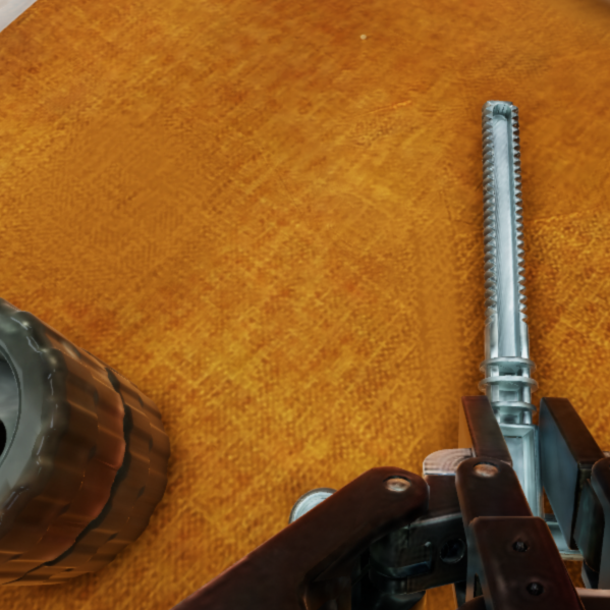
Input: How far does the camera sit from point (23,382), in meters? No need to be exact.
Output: 0.13
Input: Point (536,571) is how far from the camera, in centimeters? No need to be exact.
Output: 8
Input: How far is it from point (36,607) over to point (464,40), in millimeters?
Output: 241
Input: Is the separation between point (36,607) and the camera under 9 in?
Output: yes
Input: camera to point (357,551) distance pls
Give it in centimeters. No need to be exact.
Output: 10
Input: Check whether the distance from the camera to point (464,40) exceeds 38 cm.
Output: no
